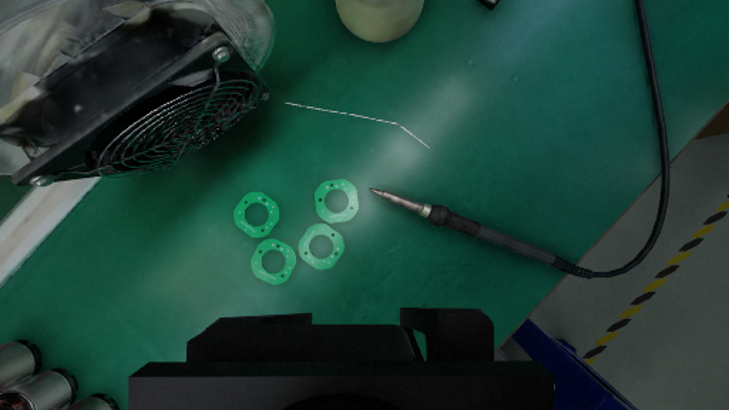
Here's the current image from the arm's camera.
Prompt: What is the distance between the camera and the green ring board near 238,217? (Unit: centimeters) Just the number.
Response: 24.6

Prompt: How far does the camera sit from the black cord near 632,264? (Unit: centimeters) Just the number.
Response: 24.0

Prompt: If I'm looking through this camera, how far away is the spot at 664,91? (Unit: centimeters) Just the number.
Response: 24.5

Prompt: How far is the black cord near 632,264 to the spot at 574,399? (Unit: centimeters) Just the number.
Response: 56.4

